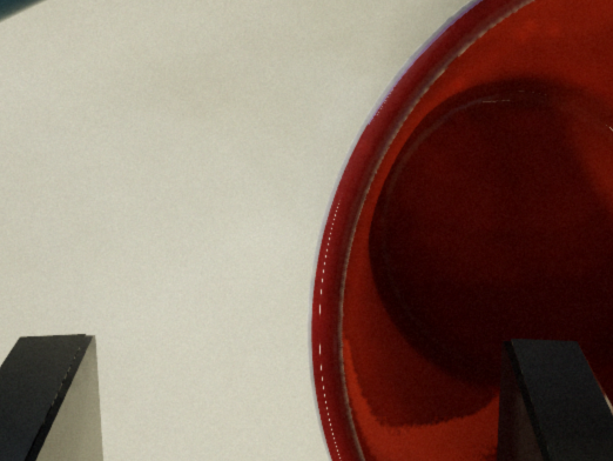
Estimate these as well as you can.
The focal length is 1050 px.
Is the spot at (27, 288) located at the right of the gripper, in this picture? No
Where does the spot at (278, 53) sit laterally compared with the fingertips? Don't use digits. One centimetre to the left
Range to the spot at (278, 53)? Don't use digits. Twenty-two centimetres
